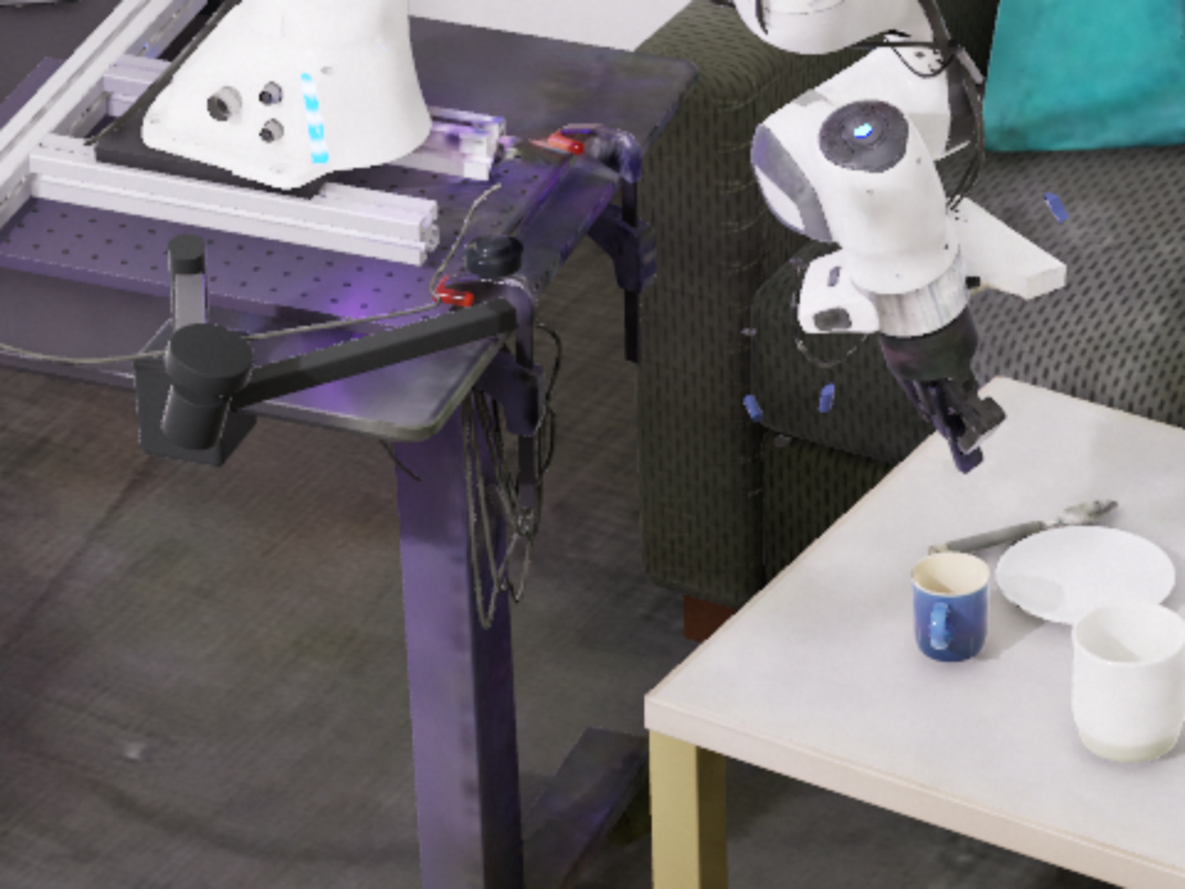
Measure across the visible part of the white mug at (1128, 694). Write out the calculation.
True size ≈ 12.4 cm
Endpoints: (1128, 600), (1128, 763)
Size in pixels = 763 − 600 = 163 px
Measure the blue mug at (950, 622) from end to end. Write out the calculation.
True size ≈ 8.6 cm
Endpoints: (950, 553), (950, 661)
Size in pixels = 661 − 553 = 108 px
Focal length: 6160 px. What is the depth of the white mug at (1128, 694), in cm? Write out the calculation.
Depth = focal length × true size ÷ size in pixels = 6160 × 12.4 ÷ 163 = 468.6 cm
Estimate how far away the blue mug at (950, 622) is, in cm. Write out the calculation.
Depth = focal length × true size ÷ size in pixels = 6160 × 8.6 ÷ 108 = 490.5 cm
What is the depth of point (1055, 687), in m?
4.756
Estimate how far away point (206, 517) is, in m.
5.863
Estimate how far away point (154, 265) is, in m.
4.739
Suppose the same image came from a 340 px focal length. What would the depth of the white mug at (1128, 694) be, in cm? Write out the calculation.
Depth = focal length × true size ÷ size in pixels = 340 × 12.4 ÷ 163 = 25.9 cm
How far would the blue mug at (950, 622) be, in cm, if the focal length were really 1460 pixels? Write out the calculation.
Depth = focal length × true size ÷ size in pixels = 1460 × 8.6 ÷ 108 = 116.3 cm
